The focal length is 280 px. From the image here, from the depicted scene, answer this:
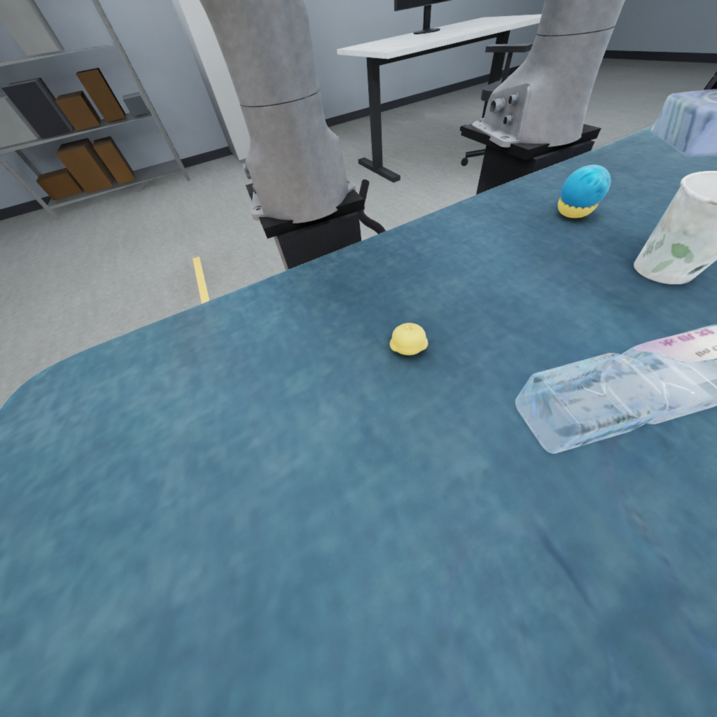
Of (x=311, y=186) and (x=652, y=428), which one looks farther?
(x=311, y=186)

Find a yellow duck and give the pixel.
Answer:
(413, 339)

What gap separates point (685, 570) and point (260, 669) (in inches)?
9.67

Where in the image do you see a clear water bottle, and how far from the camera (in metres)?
(571, 398), 0.182 metres

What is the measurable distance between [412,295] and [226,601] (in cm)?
30.7

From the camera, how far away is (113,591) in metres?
0.185

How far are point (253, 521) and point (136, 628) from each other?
0.082 metres

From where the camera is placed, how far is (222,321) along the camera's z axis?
338mm

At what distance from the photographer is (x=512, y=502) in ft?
0.627

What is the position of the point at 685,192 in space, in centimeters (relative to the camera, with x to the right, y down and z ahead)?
(29.7, -15.1, 25.8)

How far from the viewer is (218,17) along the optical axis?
30.1cm

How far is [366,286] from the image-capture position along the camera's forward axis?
34.9cm

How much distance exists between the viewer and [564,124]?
0.510 m

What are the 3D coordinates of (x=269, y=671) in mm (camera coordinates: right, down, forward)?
(-49, 171, 154)

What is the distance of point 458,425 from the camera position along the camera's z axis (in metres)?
0.228

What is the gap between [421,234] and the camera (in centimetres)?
40.8

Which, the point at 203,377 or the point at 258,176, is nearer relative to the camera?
the point at 203,377

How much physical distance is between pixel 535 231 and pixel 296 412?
1.280 ft

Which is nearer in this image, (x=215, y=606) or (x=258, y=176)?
(x=215, y=606)
